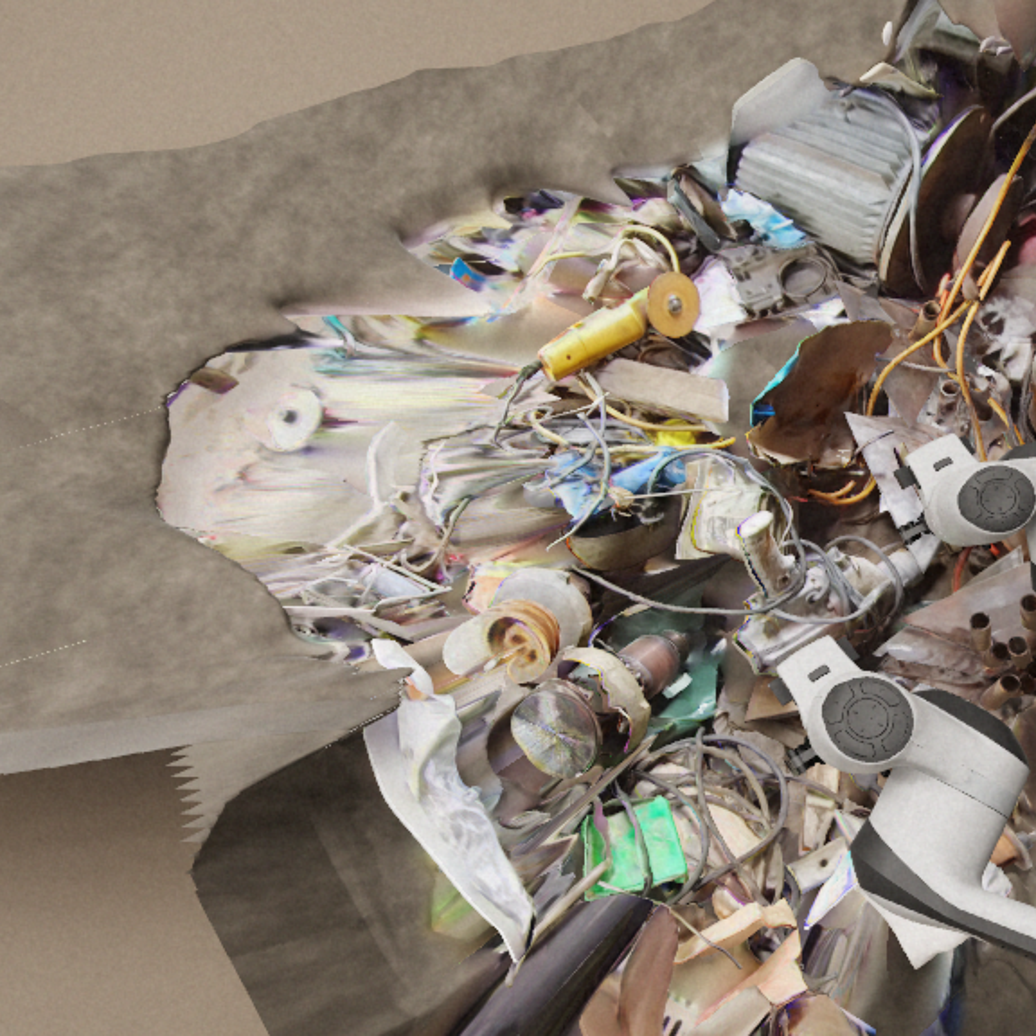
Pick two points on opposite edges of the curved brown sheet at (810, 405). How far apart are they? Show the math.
Actual size ≈ 20.1 cm
Edges: (789, 465), (839, 323)
Apparent size = √((839 − 789)² + (465 − 323)²) = 151 px
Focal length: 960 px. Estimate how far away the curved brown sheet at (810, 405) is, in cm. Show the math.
Depth = focal length × actual size / apparent size = 960 × 20.1 / 151 = 127.8 cm
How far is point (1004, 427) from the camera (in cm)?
135.2
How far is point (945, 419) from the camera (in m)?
1.34
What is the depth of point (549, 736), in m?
1.21
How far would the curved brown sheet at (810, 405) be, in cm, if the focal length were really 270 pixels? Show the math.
Depth = focal length × actual size / apparent size = 270 × 20.1 / 151 = 35.9 cm
